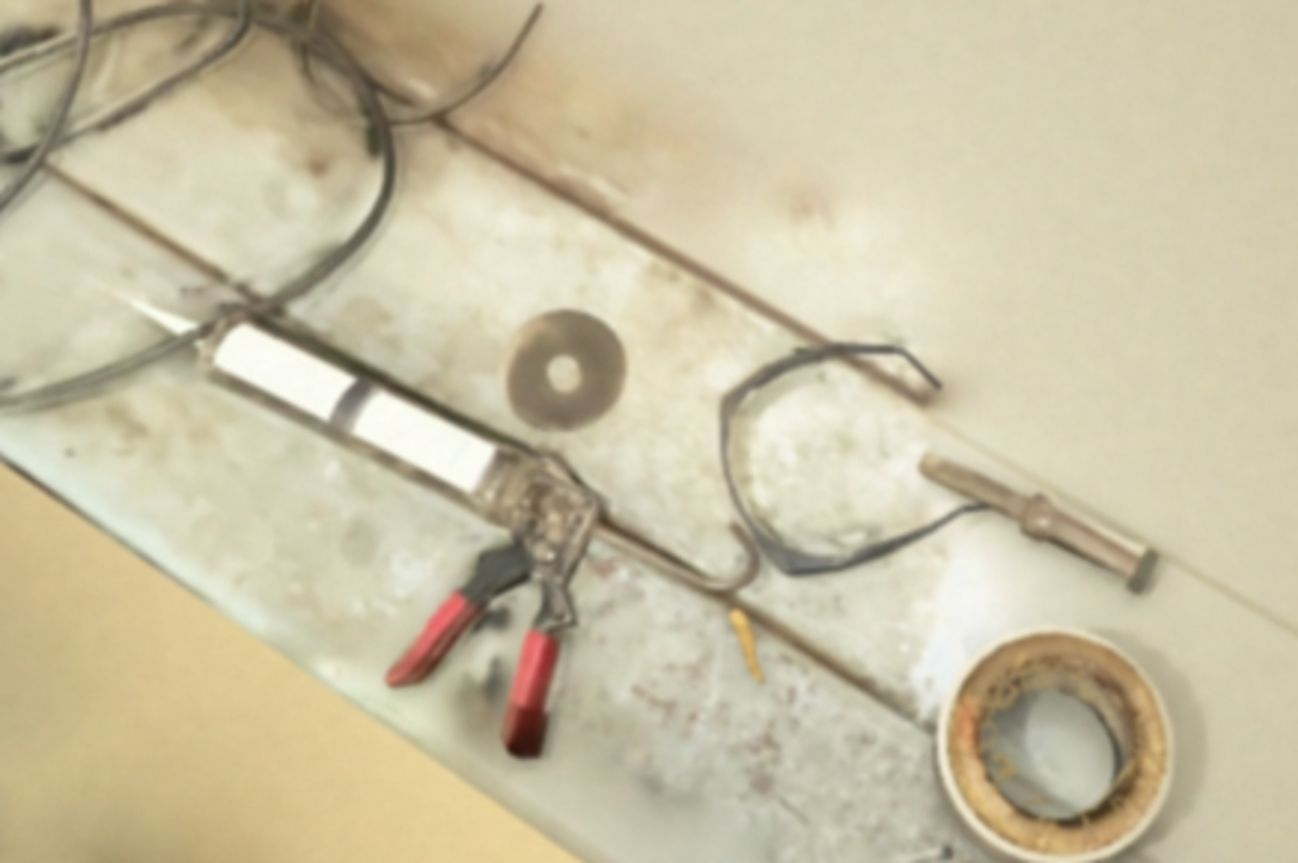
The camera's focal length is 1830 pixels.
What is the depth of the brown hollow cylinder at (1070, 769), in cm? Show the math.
Physical size ≈ 14.0 cm
Edge pixels: (965, 664), (1137, 836)
Size in pixels = sqrt((1137 - 965)^2 + (836 - 664)^2) = 243 px
Distance = focal length * physical size / size in pixels = 1830 * 14.0 / 243 = 105.4 cm
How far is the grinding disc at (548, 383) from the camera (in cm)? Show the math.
Physical size ≈ 9.1 cm
Edge pixels: (516, 416), (607, 325)
Size in pixels = sqrt((607 - 516)^2 + (416 - 325)^2) = 129 px
Distance = focal length * physical size / size in pixels = 1830 * 9.1 / 129 = 129.1 cm
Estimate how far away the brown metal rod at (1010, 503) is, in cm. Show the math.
Physical size ≈ 16.6 cm
Edge pixels: (922, 458), (1148, 574)
Size in pixels = sqrt((1148 - 922)^2 + (574 - 458)^2) = 254 px
Distance = focal length * physical size / size in pixels = 1830 * 16.6 / 254 = 119.6 cm
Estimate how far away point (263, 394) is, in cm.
126.4
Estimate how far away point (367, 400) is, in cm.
124.1
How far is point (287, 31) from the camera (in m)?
1.398
